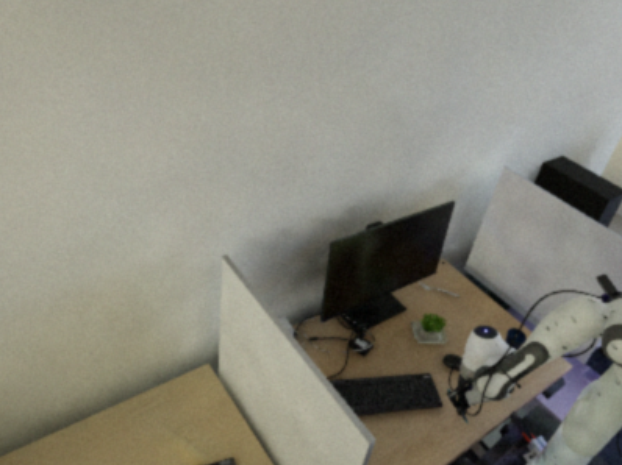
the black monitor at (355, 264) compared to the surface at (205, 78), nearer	The surface at (205, 78)
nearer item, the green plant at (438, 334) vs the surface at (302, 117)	The surface at (302, 117)
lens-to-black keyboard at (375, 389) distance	1.9m
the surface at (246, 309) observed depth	1.6m
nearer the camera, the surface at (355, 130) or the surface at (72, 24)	The surface at (72, 24)
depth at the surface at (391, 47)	1.7m
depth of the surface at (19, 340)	1.5m
